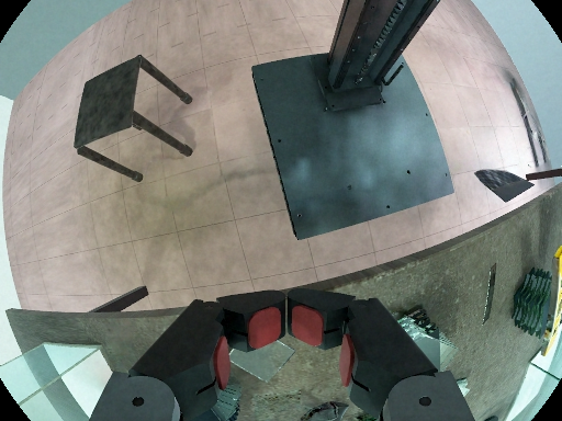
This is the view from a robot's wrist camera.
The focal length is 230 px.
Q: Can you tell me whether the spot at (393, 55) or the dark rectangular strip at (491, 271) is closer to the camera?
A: Looking at the spot at (393, 55) and the dark rectangular strip at (491, 271), what sits nearer the lens is the dark rectangular strip at (491, 271).
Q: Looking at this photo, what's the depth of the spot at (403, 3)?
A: Seen from the camera, the spot at (403, 3) lies at a depth of 215 mm.
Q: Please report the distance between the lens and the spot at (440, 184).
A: The picture puts the spot at (440, 184) at a depth of 554 mm.
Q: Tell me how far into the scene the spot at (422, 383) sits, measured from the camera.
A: In this image, the depth of the spot at (422, 383) is roughly 67 mm.
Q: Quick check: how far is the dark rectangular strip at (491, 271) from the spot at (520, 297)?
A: The real-world distance between the dark rectangular strip at (491, 271) and the spot at (520, 297) is approximately 123 mm.
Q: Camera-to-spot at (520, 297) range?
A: The camera is separated from the spot at (520, 297) by 212 mm.
